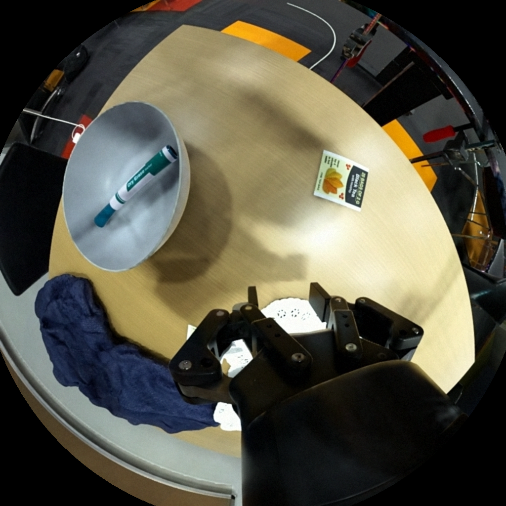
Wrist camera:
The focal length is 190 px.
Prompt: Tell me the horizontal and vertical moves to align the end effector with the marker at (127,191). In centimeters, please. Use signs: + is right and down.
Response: -16.2, -10.2

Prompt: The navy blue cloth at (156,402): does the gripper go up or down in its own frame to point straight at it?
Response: down

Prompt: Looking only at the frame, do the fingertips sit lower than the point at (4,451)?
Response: no

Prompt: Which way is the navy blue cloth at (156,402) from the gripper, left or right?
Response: left

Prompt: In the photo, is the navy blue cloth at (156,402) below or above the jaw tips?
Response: below

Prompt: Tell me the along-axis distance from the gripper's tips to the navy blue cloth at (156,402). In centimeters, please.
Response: 0.9

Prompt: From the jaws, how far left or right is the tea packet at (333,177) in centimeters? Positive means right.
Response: 6.3

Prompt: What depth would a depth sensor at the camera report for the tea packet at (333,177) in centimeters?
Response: 18.2

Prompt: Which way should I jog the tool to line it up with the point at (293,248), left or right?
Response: right

